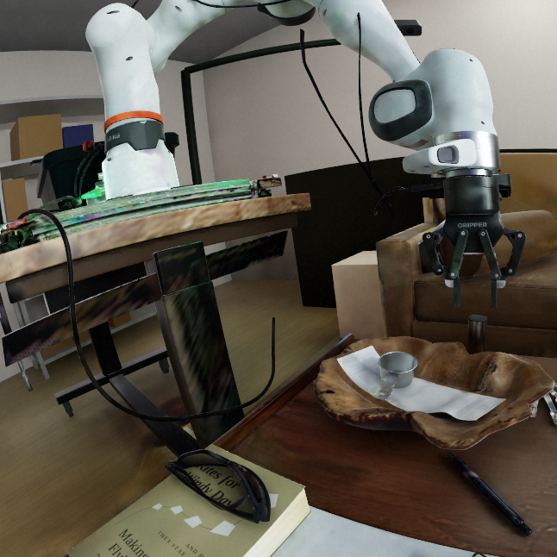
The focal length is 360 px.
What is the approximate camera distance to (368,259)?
1.68 m

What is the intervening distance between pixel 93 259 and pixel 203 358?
0.25 meters

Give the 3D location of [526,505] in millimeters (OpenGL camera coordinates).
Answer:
(222, -205, -220)

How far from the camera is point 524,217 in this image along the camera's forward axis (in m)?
0.93

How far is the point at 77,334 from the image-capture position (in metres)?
0.45

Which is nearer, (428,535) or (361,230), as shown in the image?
(428,535)

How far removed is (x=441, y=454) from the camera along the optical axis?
0.33m

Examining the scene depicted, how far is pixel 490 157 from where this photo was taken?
1.184 feet

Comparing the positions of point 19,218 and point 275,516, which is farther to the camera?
point 19,218

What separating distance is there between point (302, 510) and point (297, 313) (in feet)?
6.71

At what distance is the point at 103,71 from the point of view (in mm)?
539

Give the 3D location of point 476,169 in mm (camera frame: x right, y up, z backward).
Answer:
(235, 141, -375)

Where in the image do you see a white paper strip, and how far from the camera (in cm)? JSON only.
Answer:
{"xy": [471, 408], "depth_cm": 35.1}

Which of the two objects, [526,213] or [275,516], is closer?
[275,516]

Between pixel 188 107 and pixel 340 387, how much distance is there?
0.87 meters

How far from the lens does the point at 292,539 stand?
26.0cm

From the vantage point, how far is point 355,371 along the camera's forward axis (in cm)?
49.5

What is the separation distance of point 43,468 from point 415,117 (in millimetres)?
1526
